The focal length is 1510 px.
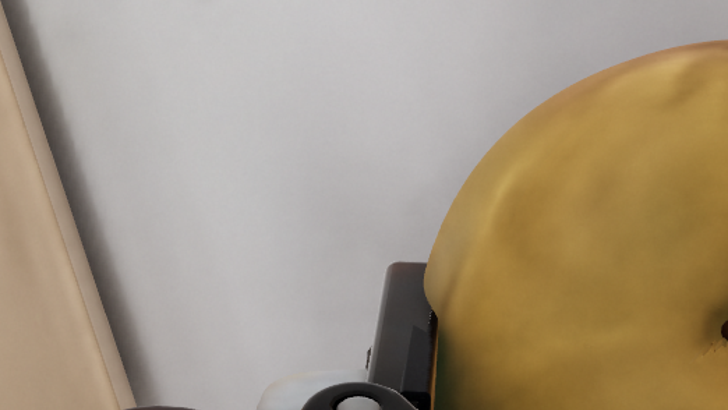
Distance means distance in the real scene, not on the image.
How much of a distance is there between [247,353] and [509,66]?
72 mm

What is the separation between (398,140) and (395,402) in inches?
5.06

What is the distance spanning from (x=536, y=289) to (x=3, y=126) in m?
0.125

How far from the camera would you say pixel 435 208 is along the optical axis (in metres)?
0.277

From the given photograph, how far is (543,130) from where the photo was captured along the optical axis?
17.8 centimetres

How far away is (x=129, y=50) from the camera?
0.284 meters

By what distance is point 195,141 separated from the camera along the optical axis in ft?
0.920

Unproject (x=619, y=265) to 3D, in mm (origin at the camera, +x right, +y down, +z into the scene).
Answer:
(29, 7, 168)

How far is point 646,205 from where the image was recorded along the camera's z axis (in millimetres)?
169

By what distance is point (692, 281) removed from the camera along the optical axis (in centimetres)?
17.0

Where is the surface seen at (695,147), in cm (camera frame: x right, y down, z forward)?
(3.8, -0.7, 17.1)

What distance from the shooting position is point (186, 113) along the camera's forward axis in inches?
11.07

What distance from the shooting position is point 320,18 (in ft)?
0.929

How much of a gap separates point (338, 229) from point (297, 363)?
0.025m

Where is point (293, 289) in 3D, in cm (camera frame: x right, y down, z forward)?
(-1.3, 1.5, 27.5)

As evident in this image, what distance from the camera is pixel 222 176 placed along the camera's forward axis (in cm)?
27.9

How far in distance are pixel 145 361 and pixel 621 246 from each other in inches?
5.03
